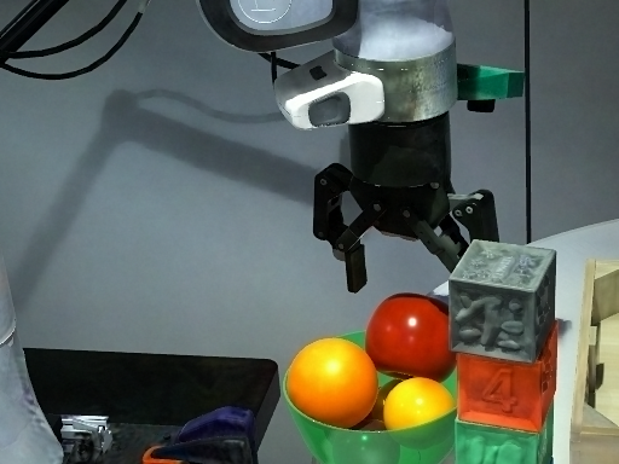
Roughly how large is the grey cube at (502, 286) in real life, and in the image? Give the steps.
Real span: about 7.4 cm
Endpoints: (494, 358), (508, 244)
Apparent span = sqrt((508 - 494)^2 + (358 - 244)^2) = 115 px
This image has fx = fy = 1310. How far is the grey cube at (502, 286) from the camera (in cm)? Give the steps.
Distance from the camera = focal length * real span / apparent span = 1310 * 7.4 / 115 = 84.3 cm
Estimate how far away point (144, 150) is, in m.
1.88
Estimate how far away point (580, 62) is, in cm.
168.8
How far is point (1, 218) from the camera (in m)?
1.98
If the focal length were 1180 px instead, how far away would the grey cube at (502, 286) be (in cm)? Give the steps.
Distance from the camera = focal length * real span / apparent span = 1180 * 7.4 / 115 = 75.9 cm
